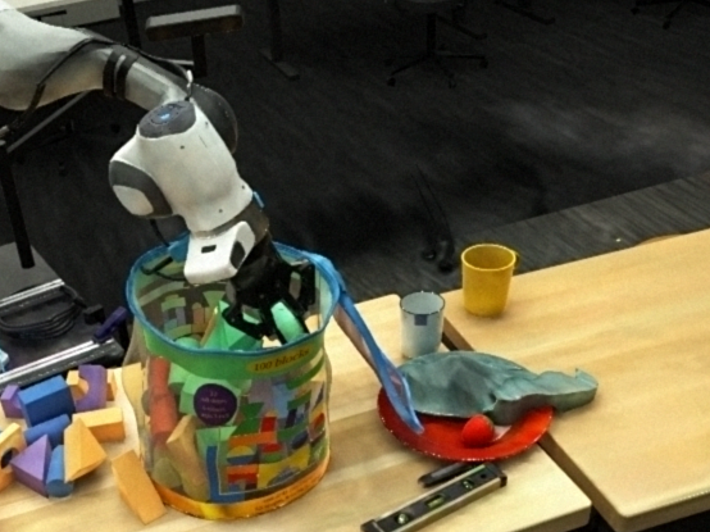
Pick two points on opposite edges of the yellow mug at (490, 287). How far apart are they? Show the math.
Physical size ≈ 12.9 cm
Endpoints: (490, 244), (490, 317)
Size in the image = 317 - 244 = 73 px
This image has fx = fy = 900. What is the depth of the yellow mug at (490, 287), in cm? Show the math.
Distance from the camera = focal length * physical size / size in the image = 900 * 12.9 / 73 = 159.0 cm
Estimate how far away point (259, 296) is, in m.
1.136
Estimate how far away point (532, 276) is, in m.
1.676
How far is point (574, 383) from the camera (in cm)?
135.3
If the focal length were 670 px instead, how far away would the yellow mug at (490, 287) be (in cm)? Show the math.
Distance from the camera = focal length * physical size / size in the image = 670 * 12.9 / 73 = 118.4 cm
